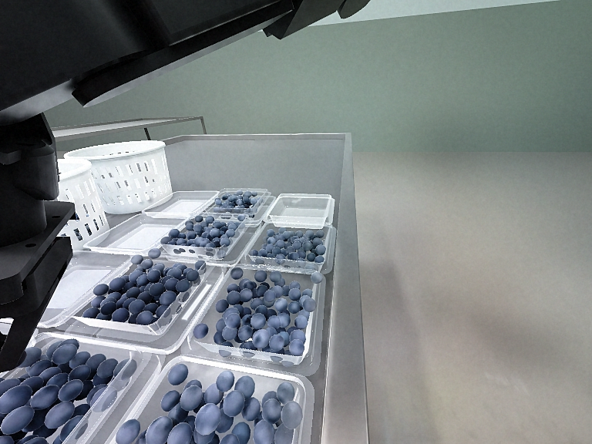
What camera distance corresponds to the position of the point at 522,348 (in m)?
1.04

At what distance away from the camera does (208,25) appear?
124mm

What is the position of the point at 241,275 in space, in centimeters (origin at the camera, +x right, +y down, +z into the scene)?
(-6.5, 6.4, 26.7)

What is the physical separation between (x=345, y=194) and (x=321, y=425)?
37.2 centimetres

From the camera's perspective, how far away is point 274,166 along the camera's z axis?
0.77 m

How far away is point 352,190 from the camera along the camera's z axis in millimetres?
468

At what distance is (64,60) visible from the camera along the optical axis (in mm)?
96

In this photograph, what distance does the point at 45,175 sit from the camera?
0.12 meters

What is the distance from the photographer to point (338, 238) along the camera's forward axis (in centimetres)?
31.3

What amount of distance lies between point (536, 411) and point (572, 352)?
0.41m

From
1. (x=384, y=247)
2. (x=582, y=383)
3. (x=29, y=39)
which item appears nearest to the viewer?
(x=29, y=39)

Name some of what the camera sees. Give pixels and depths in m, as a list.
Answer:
- blueberries (206,416): 0.135 m
- open clamshell (104,405): 0.152 m

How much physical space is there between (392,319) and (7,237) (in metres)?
1.38

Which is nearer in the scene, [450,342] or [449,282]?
[450,342]

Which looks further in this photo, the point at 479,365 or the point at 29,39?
the point at 479,365

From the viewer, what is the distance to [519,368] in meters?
0.97

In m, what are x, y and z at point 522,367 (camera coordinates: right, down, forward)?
(0.981, 0.630, 0.971)

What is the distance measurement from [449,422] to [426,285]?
28.29 inches
